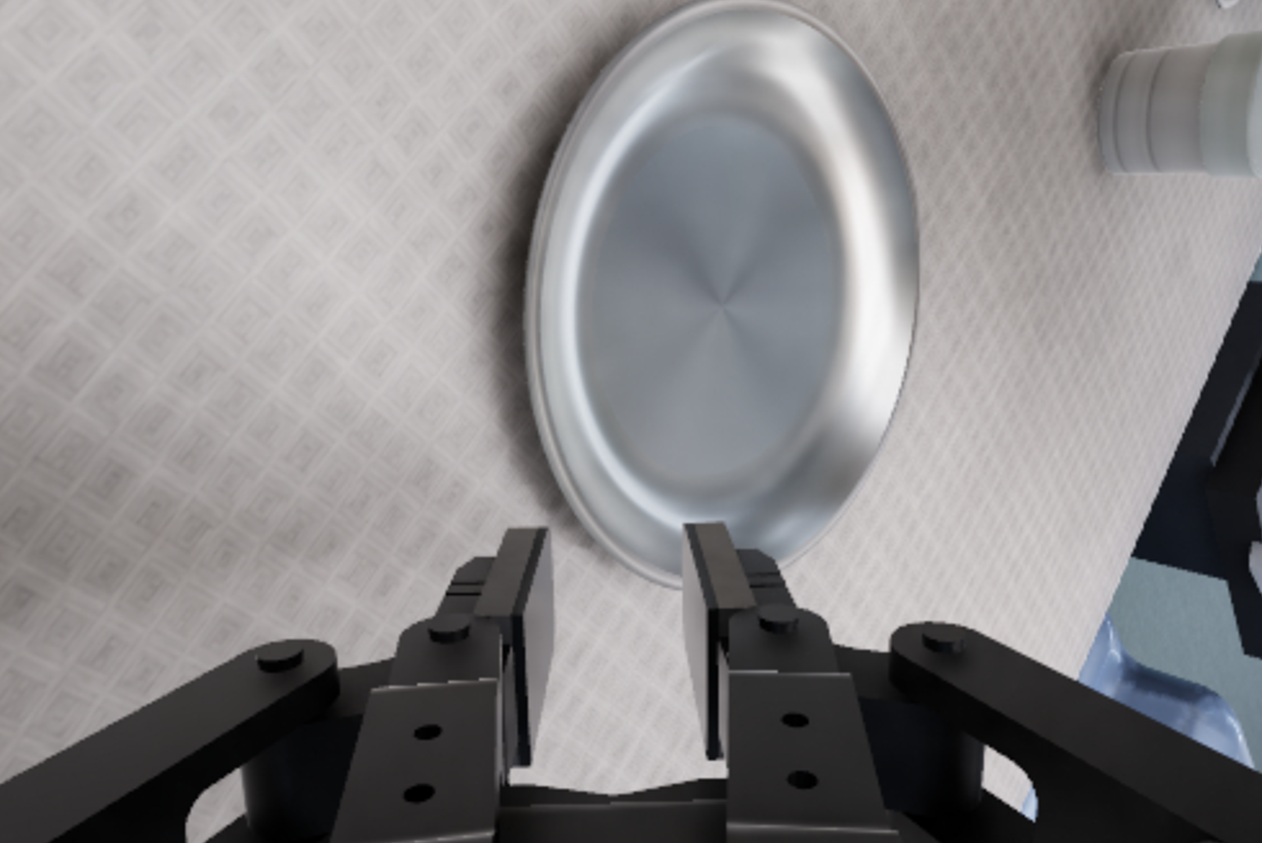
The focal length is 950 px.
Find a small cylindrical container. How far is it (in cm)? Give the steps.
Position in the image: (1144, 83)
Edge pixels: (1157, 49), (1157, 174)
Apparent size = 174 − 49 = 125 px
Real size ≈ 4.6 cm
Distance = focal length × real size ÷ apparent size = 950 × 4.6 ÷ 125 = 35.0 cm
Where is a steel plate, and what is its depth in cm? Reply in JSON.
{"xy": [743, 336], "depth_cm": 24.8}
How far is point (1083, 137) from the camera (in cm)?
36.6
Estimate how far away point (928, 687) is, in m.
0.104
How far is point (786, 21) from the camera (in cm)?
22.1
